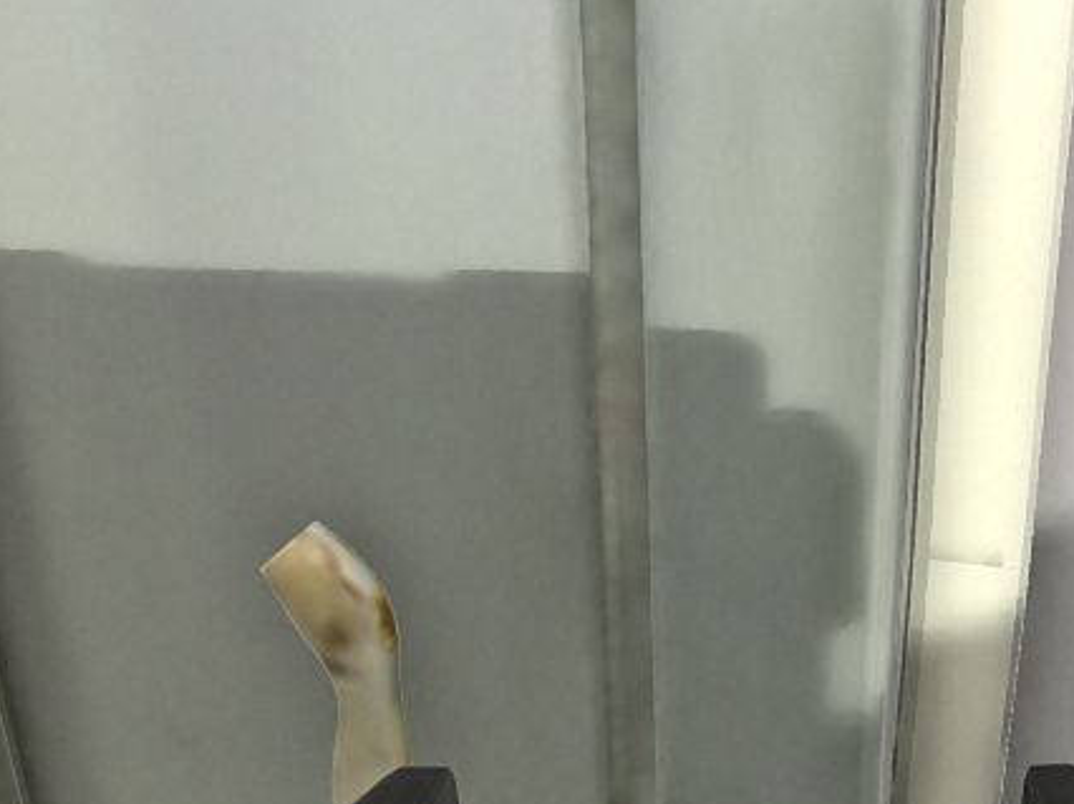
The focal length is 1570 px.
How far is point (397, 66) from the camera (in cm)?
14.0
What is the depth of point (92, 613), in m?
0.177
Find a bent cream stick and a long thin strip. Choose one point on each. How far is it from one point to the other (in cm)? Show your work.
Bent cream stick: at (371, 646), depth ~ 16.1 cm
Long thin strip: at (997, 318), depth ~ 12.7 cm
Offset across the image ~ 6.7 cm
Depth offset = 16.1 - 12.7 = 3.4 cm
Straight-line distance = sqrt(offset across the image**2 + depth offset**2) = sqrt(6.7**2 + 3.4**2) = 7.5 cm
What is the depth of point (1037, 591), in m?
0.152
